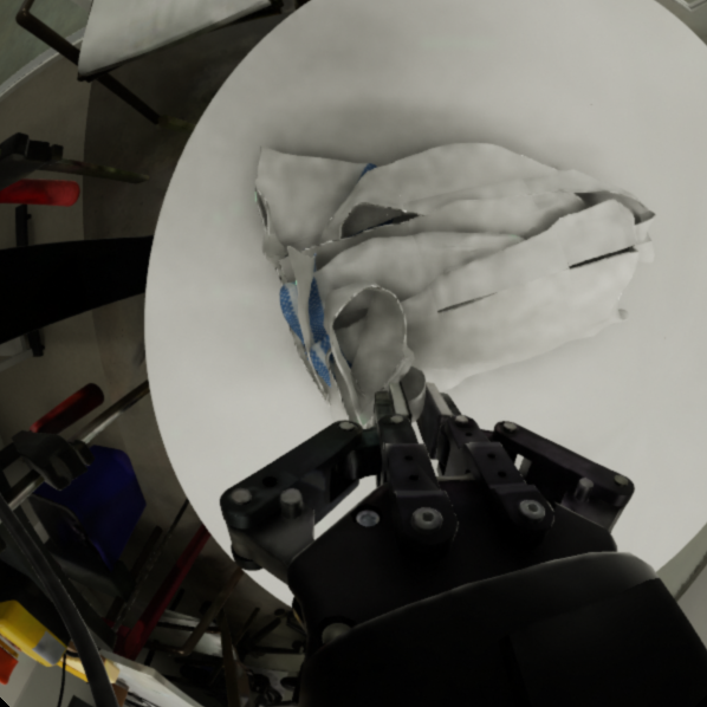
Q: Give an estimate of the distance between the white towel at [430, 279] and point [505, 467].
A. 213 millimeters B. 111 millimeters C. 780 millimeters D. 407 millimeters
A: B
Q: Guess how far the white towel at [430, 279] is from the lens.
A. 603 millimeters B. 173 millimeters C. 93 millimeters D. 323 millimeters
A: B
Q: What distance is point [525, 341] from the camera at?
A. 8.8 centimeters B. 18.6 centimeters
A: B
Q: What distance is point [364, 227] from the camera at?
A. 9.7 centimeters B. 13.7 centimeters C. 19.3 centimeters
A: C
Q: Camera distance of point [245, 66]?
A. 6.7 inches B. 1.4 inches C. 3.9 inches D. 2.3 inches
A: A
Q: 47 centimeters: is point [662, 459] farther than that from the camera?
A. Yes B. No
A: B
